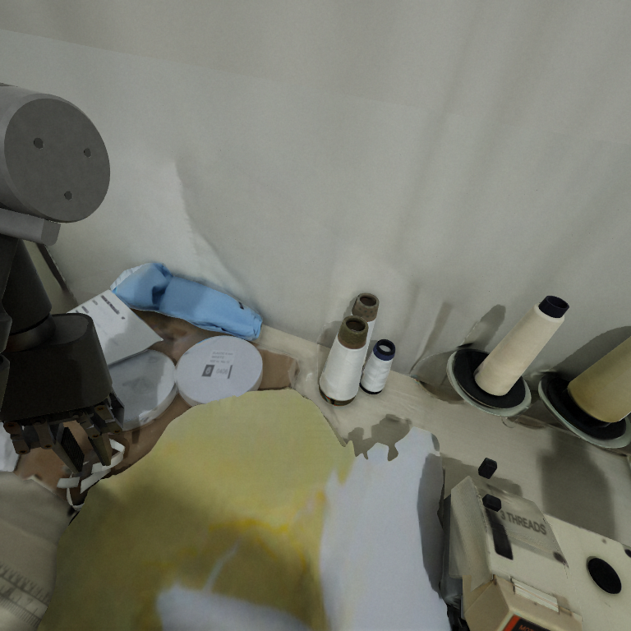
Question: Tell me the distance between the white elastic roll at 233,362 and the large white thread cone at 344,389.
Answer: I'd say 8.2 inches.

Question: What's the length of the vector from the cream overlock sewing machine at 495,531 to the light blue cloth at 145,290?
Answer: Approximately 27.0 inches.

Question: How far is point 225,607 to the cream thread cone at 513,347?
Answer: Around 18.0 inches, point to point.

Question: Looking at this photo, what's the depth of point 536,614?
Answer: 8.6 inches from the camera.

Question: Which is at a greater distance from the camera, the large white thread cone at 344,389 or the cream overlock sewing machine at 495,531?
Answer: I think the large white thread cone.

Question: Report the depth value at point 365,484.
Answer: Depth: 14.7 inches.

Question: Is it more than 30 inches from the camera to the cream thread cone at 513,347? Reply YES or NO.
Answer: NO

